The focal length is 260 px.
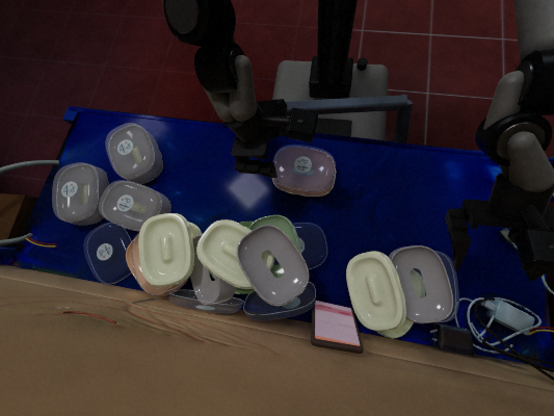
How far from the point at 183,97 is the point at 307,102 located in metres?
0.850

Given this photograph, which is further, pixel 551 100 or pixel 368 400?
pixel 551 100

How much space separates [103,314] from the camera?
13.94 inches

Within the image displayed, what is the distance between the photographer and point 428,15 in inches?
51.26

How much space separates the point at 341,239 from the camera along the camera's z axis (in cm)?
53.4

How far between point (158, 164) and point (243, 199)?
0.703ft

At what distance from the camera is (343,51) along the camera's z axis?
2.643 feet

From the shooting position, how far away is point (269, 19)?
1429mm

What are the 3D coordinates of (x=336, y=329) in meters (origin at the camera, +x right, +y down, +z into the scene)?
(0.092, 0.186, 0.395)

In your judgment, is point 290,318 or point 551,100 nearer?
point 551,100

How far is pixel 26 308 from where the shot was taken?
333mm

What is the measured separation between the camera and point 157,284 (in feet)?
1.607

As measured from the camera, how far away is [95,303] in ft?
1.333

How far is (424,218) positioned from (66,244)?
2.582ft

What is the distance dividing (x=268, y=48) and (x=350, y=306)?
1.373m

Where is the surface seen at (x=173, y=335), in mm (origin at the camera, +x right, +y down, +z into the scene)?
(-120, 149, 312)

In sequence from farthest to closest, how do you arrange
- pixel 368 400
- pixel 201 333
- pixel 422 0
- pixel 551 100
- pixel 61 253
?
pixel 422 0, pixel 61 253, pixel 201 333, pixel 551 100, pixel 368 400
